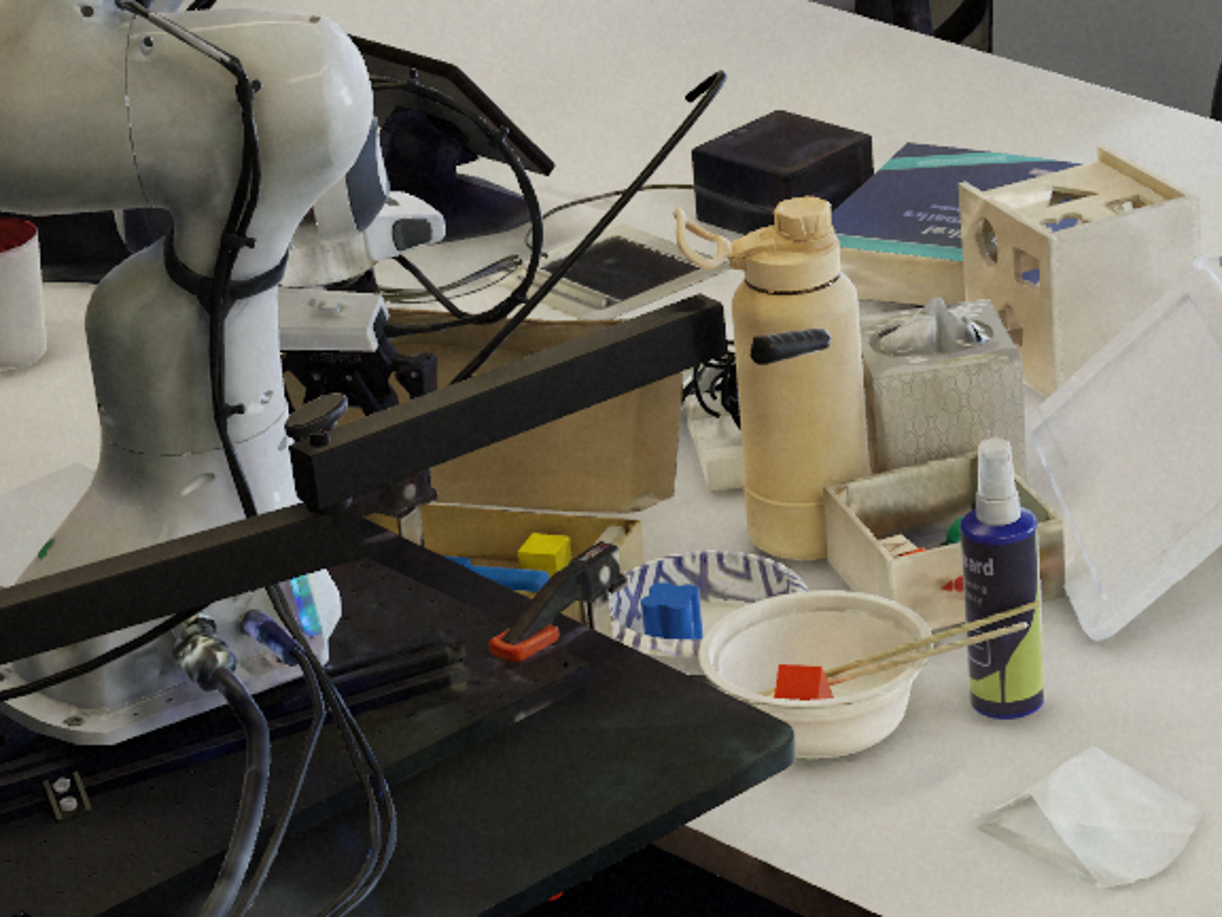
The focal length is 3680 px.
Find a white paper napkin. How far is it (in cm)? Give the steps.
Position in the image: (1131, 839)
Endpoints: (1031, 785), (1170, 863)
Size in pixels = sqrt((1170 - 1031)^2 + (863 - 785)^2) = 159 px
Real size: about 9.9 cm
Distance from the camera = focal length * real size / size in pixels = 3680 * 9.9 / 159 = 229.1 cm
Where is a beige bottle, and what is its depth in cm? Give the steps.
Position in the image: (781, 429)
Endpoints: (740, 421), (865, 413)
Size in pixels = sqrt((865 - 740)^2 + (421 - 413)^2) = 125 px
Real size: about 9.0 cm
Distance from the camera = focal length * real size / size in pixels = 3680 * 9.0 / 125 = 265.0 cm
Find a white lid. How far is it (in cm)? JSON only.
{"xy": [1216, 440], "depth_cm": 256.9}
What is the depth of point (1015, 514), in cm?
239.3
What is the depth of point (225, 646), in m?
2.134
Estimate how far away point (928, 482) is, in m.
2.665
